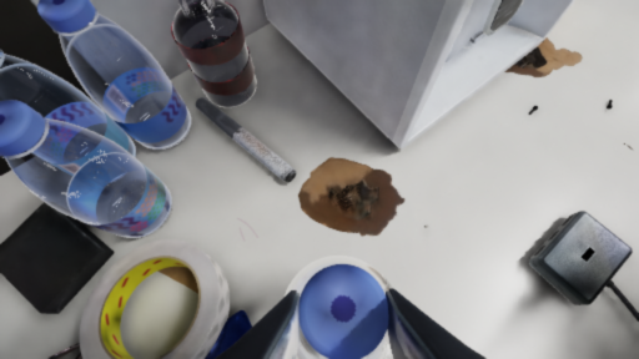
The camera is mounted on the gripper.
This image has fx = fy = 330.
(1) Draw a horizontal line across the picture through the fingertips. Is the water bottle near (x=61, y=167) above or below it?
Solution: above
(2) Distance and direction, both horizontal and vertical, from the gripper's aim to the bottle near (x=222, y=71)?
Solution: 10.9 centimeters left, then 9.6 centimeters up
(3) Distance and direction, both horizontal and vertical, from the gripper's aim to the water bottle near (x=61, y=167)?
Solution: 17.4 centimeters left, then 3.0 centimeters up
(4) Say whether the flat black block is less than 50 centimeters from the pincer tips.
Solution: yes
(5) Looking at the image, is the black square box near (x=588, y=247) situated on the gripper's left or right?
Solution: right
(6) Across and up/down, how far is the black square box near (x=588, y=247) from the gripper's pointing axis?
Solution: 22.1 centimeters right, then 5.5 centimeters down
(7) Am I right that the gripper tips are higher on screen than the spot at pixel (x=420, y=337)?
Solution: yes
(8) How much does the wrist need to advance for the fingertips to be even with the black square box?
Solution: 16.2 centimeters
